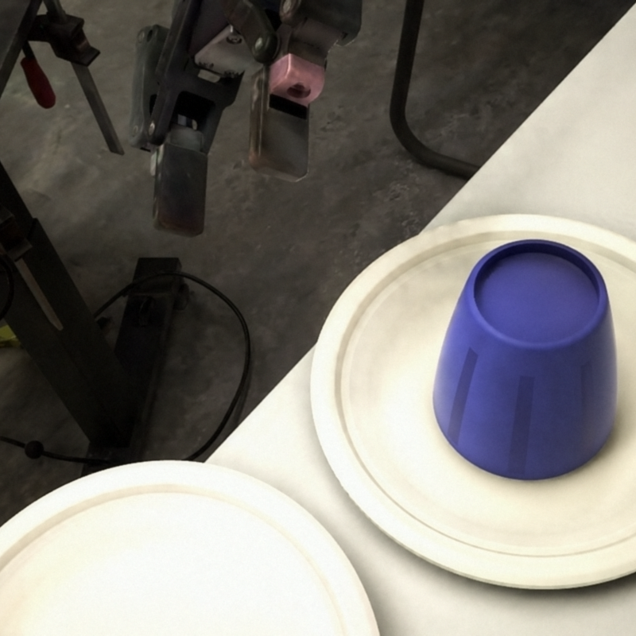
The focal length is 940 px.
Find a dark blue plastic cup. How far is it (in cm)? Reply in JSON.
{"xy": [553, 342], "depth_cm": 33.1}
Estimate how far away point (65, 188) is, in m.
1.760
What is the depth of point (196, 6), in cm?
38.6
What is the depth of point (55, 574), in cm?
37.7
